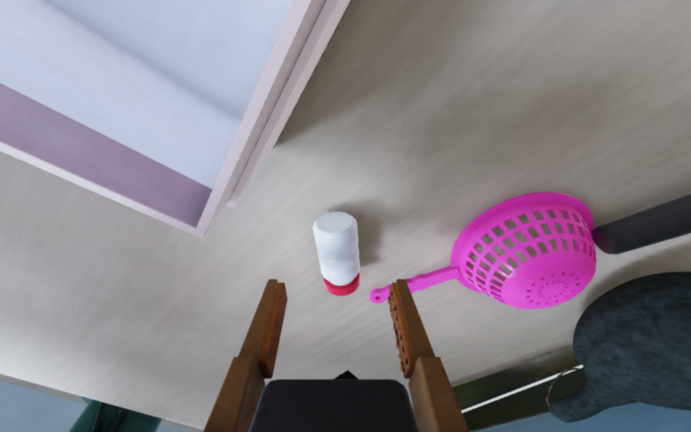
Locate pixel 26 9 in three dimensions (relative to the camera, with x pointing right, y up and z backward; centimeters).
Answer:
(-9.4, 6.1, -7.2)

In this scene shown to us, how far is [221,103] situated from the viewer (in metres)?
0.100

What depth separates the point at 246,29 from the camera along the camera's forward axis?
0.285ft

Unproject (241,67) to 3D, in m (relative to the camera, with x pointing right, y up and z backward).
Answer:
(-0.039, 0.055, -0.093)

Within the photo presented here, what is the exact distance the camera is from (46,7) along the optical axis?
0.258 ft

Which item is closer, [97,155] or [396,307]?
[97,155]

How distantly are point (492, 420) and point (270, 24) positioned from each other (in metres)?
0.301

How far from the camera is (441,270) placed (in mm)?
157

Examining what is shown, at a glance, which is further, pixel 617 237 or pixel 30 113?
pixel 617 237

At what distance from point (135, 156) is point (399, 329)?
0.099 meters

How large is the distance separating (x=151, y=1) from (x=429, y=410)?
0.506 feet

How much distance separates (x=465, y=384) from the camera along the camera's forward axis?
239 mm

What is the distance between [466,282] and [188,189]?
0.162m

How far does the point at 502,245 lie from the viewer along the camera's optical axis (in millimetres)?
128

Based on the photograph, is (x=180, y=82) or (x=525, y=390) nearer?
(x=180, y=82)

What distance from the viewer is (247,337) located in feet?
0.292

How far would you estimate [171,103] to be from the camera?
0.082 m
